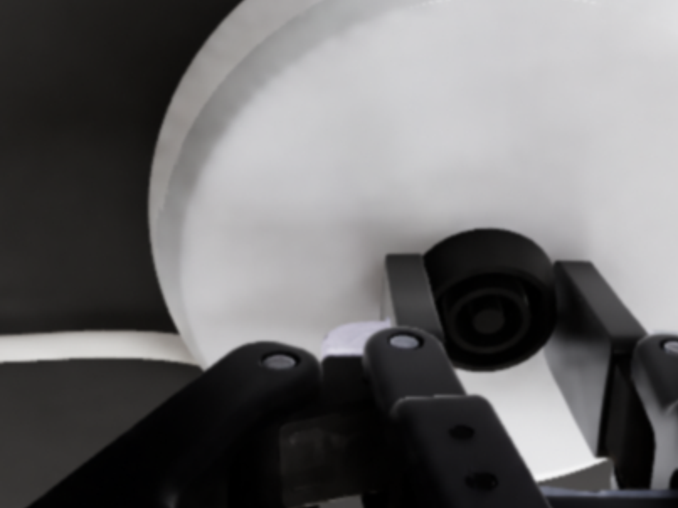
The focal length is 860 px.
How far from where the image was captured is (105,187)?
21.7 centimetres

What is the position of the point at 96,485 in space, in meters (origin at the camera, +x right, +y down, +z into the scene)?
(-0.026, 0.025, 0.093)

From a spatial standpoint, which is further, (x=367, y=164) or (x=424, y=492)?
(x=367, y=164)

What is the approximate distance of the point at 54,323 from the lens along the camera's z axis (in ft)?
0.793

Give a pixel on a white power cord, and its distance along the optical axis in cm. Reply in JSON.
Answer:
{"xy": [79, 343], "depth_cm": 20.7}

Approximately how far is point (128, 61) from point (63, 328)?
3.32 inches

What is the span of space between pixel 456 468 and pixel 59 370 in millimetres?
187

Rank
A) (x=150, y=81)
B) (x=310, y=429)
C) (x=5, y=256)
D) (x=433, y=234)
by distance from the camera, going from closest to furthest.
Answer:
(x=310, y=429), (x=433, y=234), (x=150, y=81), (x=5, y=256)

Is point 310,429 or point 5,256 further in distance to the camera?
point 5,256

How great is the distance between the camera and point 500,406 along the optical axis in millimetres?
191

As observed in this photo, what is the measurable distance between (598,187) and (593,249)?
0.014 meters

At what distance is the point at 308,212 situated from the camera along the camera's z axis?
16.3 cm

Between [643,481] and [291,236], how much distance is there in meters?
0.075

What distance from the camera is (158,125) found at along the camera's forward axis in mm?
208

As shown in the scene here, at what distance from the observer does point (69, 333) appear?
20.9 centimetres

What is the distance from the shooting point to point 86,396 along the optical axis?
0.843 feet

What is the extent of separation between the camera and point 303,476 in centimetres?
12.1

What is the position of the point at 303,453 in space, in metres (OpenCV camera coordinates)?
(-0.005, 0.028, 0.120)
